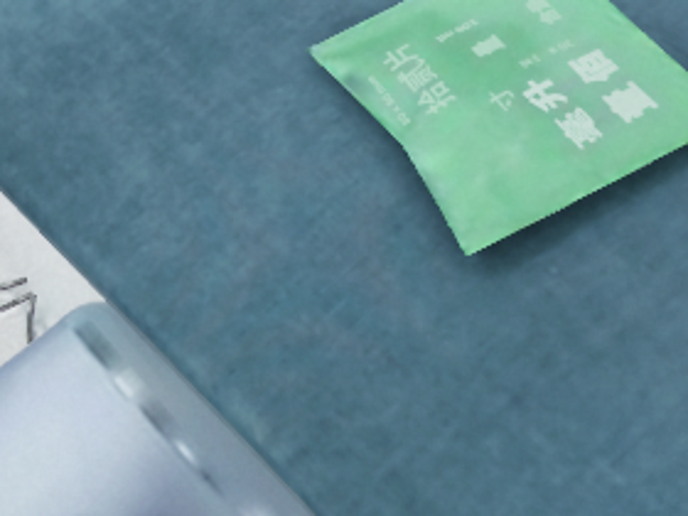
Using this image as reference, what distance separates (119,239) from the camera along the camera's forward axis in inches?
14.83

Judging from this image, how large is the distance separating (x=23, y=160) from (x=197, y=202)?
6.8 cm

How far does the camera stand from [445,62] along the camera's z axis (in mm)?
374

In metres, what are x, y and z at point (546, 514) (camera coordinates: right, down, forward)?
(0.052, 0.066, 0.313)

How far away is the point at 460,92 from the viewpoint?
36.8 centimetres

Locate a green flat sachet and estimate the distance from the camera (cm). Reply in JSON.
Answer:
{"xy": [495, 47], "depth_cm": 37.6}

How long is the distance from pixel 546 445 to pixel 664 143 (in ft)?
0.316

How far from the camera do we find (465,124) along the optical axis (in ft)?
1.190

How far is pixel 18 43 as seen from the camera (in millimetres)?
423

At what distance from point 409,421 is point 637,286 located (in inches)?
2.91

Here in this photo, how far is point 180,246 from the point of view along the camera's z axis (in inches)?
14.60

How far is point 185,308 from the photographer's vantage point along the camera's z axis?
36.1cm

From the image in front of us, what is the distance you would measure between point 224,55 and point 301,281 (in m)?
0.094

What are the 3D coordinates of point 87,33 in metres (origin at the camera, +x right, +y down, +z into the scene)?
(-0.092, -0.081, 0.420)

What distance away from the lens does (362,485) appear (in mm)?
326
